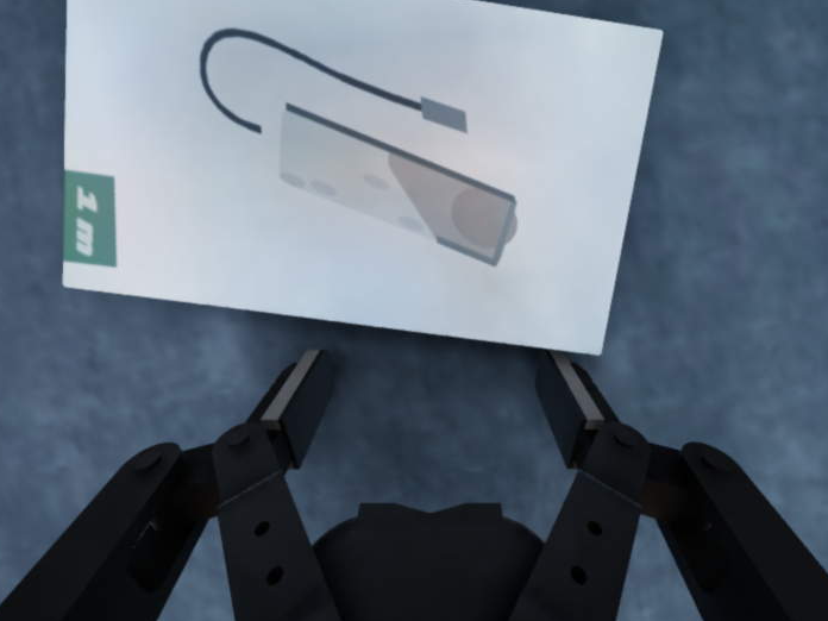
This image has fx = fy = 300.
Horizontally, the point at (722, 175) is offset from the gripper to the right.
The lateral offset of the point at (41, 187) from the gripper fingertips is 6.4 inches left.
In the wrist camera image, the vertical offset of the point at (41, 187) from the gripper's pointing line is 2.6 inches up.
In the gripper's camera frame, the direction toward the point at (722, 175) is up.
